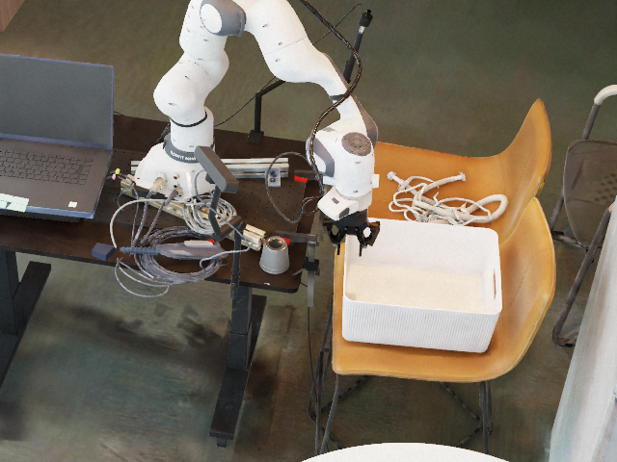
Operator: What distance separates the spot at pixel (188, 41) from the camera?
(A) 15.3 ft
(B) 7.1 ft
(C) 10.4 ft
Robot: C
Operator: Give me the direct distance from the white cord near (440, 217) to the brown leather chair near (528, 256).
(A) 2.9 ft
(B) 1.4 ft
(C) 0.6 ft
Robot: B
Operator: If I'm looking through this camera, how far away is the white bin near (430, 282)?
(A) 11.2 ft
(B) 5.5 ft
Robot: A
Operator: Camera distance of the thick white rope near (501, 212)?
(A) 18.8 ft
(B) 7.5 ft
(C) 11.8 ft
Robot: C
Operator: the camera and the white cord near (440, 217) less than 20 ft apart?
(A) Yes
(B) No
Robot: A
Operator: How much distance separates the camera from the brown leather chair near (528, 256)?
(A) 46.0 ft
(B) 22.1 ft
(C) 10.6 ft
Robot: C
Operator: Depth to the metal cup near (275, 263), please.
(A) 18.8 ft
(B) 11.1 ft
(C) 6.5 ft
(D) 3.8 ft
Robot: B
Operator: What's the length of the vector from the spot at pixel (140, 168) to the thick white rope near (501, 212)?
(A) 1.9 ft
(B) 5.6 ft
(C) 1.1 ft
(D) 3.2 ft
Robot: D
